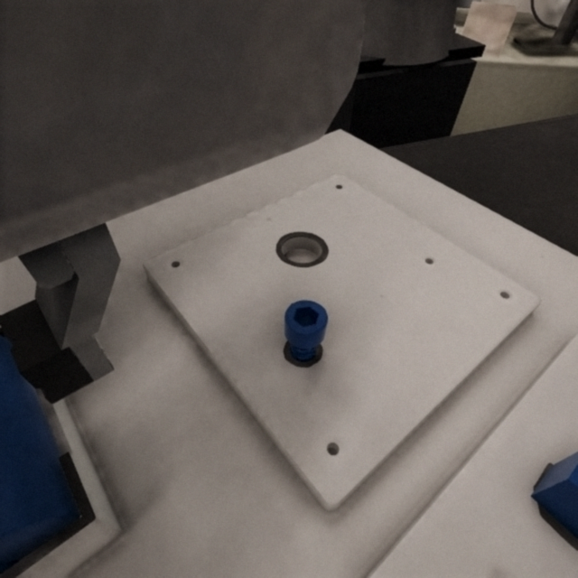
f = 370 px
camera depth of the small blue screw seen at (303, 336): 10.5 centimetres.
camera depth of the spot at pixel (220, 220): 17.9 centimetres.
camera depth of the spot at pixel (219, 302): 13.4 centimetres.
